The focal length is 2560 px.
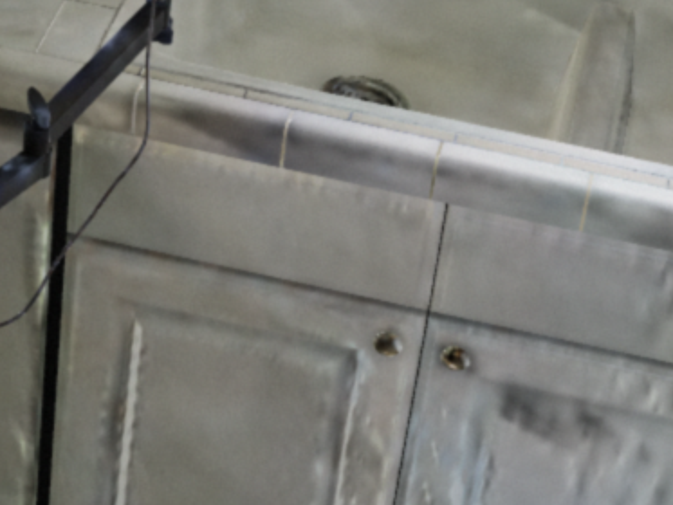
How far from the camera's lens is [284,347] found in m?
2.81

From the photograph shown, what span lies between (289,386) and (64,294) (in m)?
0.27

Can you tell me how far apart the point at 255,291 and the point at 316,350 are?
0.329ft

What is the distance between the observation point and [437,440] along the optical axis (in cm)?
283.8

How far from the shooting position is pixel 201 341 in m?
2.82

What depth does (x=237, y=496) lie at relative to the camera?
2.95 m

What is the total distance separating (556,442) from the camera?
9.203 feet

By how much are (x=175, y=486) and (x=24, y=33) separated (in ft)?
1.90

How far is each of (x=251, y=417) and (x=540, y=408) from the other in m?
0.33

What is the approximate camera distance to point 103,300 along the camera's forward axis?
110.81 inches

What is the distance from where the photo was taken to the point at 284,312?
277.3cm

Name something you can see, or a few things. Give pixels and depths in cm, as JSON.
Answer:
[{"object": "cabinet door", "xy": [251, 433], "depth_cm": 288.7}]

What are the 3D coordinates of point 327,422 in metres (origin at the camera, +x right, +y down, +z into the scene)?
(-0.010, 0.190, 2.857)

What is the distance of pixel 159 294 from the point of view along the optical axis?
2794 mm

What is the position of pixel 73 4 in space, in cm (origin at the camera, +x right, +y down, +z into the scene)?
(-28.3, -26.7, 275.8)
